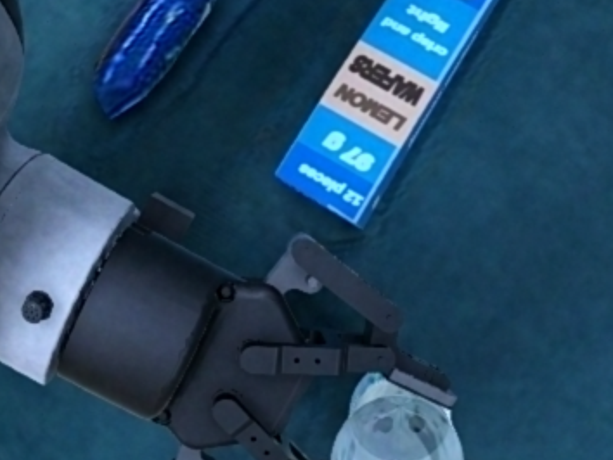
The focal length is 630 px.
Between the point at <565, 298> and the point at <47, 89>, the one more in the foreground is the point at <565, 298>.
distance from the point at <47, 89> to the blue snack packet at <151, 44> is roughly 9.8 cm
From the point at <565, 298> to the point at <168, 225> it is 23.8 cm.
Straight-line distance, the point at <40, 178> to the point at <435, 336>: 24.7 cm.
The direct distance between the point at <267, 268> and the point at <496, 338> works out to 14.8 cm.
